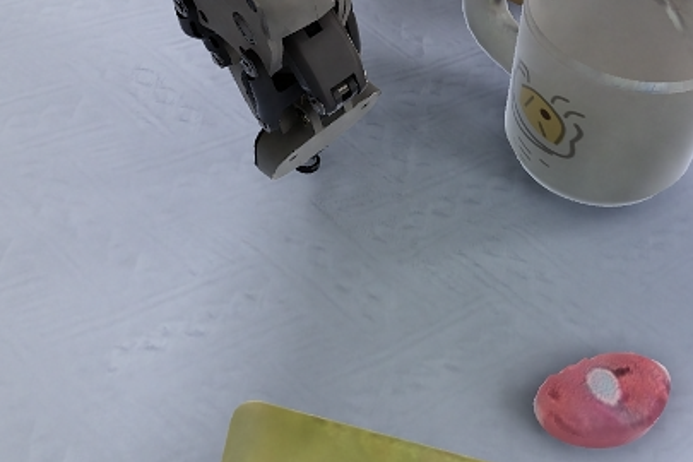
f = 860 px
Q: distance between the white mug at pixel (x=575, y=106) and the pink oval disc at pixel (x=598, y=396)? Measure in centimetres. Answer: About 12.7 cm apart.
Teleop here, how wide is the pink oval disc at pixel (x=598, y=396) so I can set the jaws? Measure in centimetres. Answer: Around 4.0 cm across.
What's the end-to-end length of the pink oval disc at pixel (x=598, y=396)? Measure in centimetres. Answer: About 5.8 cm.
